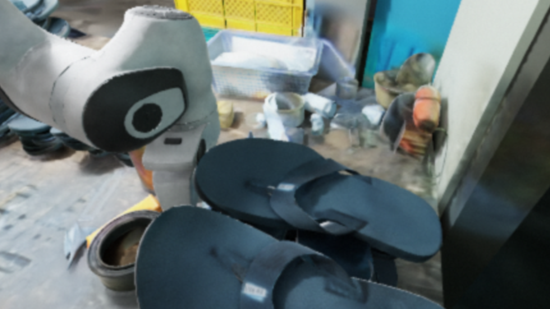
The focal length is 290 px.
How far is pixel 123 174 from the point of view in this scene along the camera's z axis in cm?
64.2

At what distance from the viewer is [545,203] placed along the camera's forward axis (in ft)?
4.245

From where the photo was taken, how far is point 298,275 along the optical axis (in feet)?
0.844

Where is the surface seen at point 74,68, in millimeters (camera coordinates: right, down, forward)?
(-182, -85, 297)

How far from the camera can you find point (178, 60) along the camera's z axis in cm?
33.4

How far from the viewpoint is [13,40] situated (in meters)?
0.309

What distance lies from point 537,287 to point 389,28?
112.8 centimetres

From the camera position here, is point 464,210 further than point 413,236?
Yes

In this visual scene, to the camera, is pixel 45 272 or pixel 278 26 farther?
pixel 278 26

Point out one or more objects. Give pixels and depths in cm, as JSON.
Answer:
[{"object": "dark strap flip flop", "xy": [234, 175], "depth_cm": 33.8}]

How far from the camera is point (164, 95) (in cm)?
31.6

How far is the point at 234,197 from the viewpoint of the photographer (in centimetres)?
32.0

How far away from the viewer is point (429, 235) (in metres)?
0.306

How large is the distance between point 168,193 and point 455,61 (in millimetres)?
631

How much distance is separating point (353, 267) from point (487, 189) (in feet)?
1.030

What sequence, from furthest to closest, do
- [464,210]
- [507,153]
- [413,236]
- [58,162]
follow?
[58,162] > [464,210] > [507,153] > [413,236]

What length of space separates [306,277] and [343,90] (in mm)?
660

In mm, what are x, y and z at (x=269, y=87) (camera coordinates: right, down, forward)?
(-2, -193, 802)
